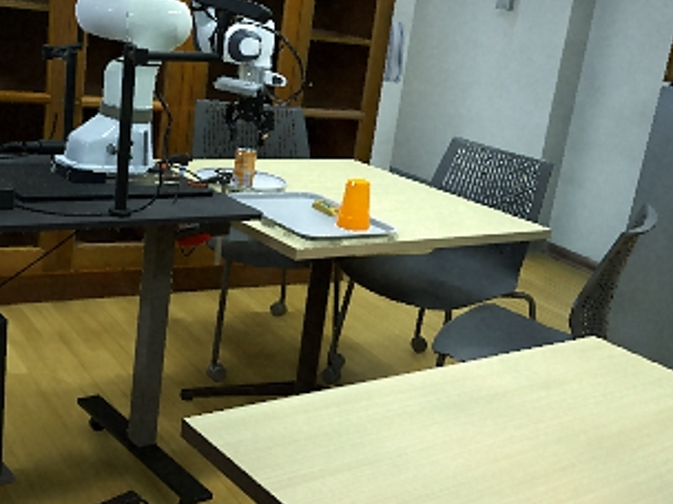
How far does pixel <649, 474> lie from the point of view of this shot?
1.26 meters.

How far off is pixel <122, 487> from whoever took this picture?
2.36 meters.

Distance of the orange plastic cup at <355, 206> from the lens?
2.28 meters.

